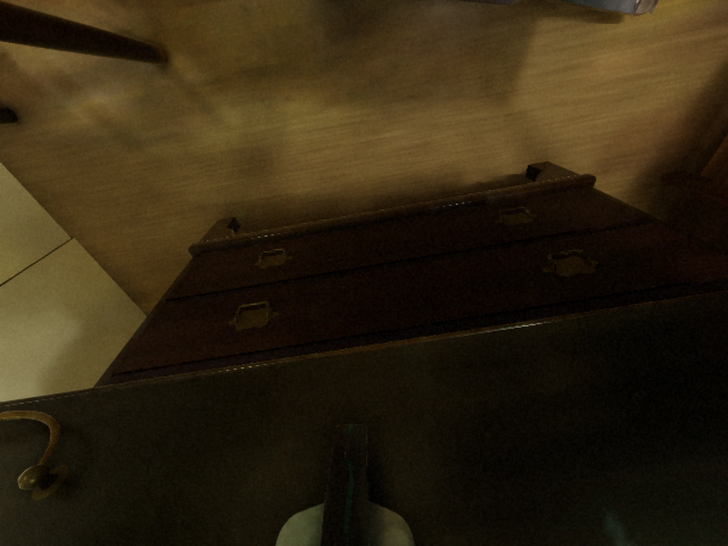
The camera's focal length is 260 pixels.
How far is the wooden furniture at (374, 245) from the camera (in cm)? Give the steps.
True size ≈ 96.5 cm
Edge pixels: (182, 278), (619, 204)
Apparent size = √((619 - 182)² + (278 - 204)²) = 443 px
Depth = focal length × true size / apparent size = 260 × 96.5 / 443 = 56.6 cm
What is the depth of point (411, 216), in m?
0.652
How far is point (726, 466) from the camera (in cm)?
8.7
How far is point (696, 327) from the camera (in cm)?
12.7
